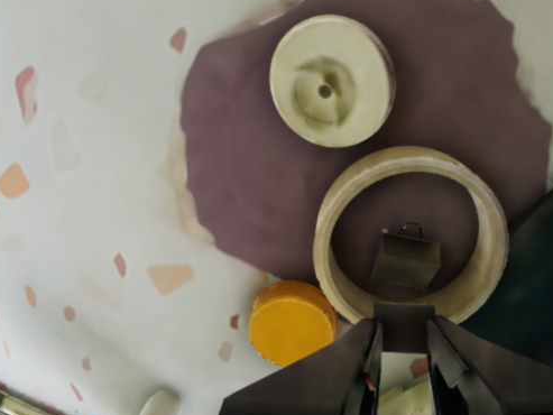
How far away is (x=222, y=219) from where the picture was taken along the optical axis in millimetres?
208

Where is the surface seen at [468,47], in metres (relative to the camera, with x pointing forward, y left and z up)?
(0.166, -0.081, 0.074)

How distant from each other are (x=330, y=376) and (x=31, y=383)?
0.300 meters

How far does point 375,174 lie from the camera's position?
16.4 centimetres

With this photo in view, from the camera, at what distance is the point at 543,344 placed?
19.3 cm

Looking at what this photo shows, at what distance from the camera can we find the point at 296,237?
20.5 cm

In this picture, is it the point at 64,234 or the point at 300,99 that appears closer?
the point at 300,99

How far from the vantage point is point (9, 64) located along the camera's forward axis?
20.1cm

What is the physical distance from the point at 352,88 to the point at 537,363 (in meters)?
0.123

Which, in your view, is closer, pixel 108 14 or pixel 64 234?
pixel 108 14

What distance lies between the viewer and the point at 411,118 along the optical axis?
18.0 centimetres

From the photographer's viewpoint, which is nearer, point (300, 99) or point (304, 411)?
point (304, 411)

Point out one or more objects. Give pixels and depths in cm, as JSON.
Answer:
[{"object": "beige tape roll", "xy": [455, 303], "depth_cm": 18.3}, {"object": "pale round disc", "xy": [330, 95], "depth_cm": 16.4}]

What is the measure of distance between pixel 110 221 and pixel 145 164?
39mm

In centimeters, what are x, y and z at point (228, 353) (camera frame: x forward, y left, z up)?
(23.3, 3.0, -8.2)

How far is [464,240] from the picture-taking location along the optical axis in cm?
19.3

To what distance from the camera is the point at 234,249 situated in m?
0.212

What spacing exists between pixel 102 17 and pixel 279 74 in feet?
0.341
